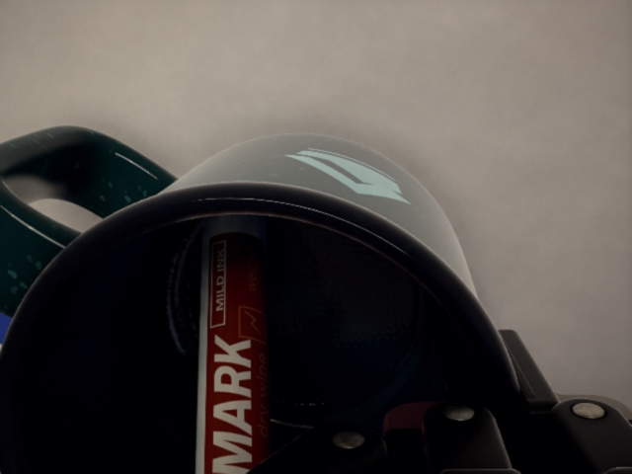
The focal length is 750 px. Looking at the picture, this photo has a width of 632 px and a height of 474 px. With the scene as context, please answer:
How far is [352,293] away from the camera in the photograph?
0.709 ft

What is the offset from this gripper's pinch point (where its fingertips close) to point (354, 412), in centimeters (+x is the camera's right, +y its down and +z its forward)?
(-2.4, 2.2, 5.6)

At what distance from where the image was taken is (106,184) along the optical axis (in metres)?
0.21

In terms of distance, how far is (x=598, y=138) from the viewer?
219 millimetres

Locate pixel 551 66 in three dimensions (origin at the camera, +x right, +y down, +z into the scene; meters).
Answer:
(0.067, -0.049, 0.215)

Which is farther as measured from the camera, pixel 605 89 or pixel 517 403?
pixel 605 89

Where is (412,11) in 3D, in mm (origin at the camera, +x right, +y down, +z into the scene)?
(28, -65, 215)

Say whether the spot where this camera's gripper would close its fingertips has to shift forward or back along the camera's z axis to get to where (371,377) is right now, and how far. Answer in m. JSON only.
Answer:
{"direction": "forward", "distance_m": 0.054}

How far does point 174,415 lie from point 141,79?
10.0 centimetres

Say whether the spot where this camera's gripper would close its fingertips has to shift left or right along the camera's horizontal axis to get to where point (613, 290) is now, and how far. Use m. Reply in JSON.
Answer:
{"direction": "right", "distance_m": 0.056}

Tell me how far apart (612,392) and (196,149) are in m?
0.15

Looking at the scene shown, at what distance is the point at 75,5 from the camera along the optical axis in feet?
0.74

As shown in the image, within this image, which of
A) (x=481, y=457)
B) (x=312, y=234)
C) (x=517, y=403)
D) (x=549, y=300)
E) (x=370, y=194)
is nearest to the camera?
(x=481, y=457)

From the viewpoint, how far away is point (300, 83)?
22.4 centimetres

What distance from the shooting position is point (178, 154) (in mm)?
233

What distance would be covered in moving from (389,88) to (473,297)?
0.350ft

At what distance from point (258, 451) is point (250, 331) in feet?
0.09

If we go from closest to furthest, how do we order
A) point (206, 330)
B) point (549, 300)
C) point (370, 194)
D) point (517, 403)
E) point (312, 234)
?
1. point (517, 403)
2. point (370, 194)
3. point (206, 330)
4. point (312, 234)
5. point (549, 300)

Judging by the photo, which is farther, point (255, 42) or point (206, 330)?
point (255, 42)

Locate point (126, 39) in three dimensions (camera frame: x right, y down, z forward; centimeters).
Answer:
(-5.7, -5.9, 22.5)

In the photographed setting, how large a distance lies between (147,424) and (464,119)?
0.406 feet

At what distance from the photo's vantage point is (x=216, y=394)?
16.6 cm

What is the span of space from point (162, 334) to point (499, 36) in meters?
0.13

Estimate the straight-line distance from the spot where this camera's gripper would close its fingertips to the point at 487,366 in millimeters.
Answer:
39

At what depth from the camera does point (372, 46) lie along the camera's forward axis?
0.718 ft

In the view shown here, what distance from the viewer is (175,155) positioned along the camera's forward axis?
0.23m

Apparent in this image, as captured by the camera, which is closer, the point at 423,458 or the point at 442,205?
the point at 423,458
